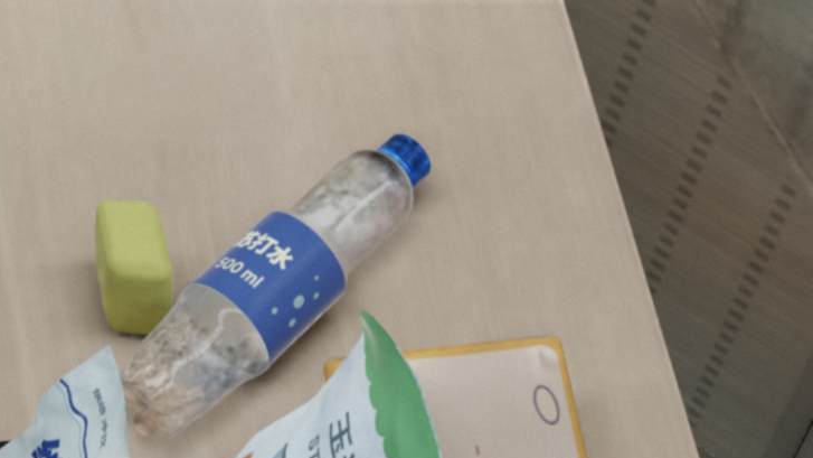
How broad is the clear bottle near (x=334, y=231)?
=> Close to 0.06 m.
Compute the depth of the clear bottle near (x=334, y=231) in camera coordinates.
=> Estimated at 1.49 m.
